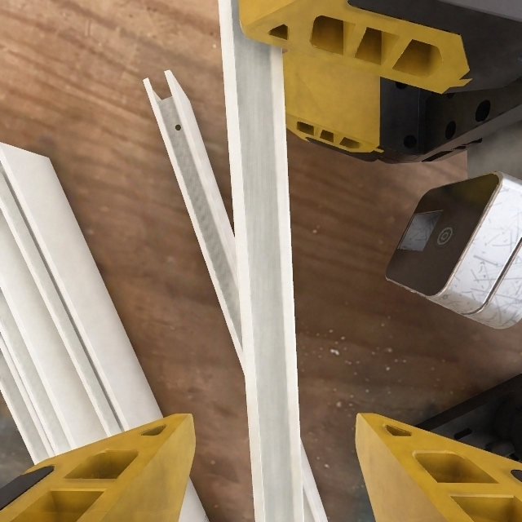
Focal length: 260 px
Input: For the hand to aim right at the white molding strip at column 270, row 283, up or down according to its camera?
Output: up
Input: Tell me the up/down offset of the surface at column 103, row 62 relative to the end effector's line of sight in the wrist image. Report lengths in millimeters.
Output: 173 up
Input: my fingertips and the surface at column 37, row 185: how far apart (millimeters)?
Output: 224
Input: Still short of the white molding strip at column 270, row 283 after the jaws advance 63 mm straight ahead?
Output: No
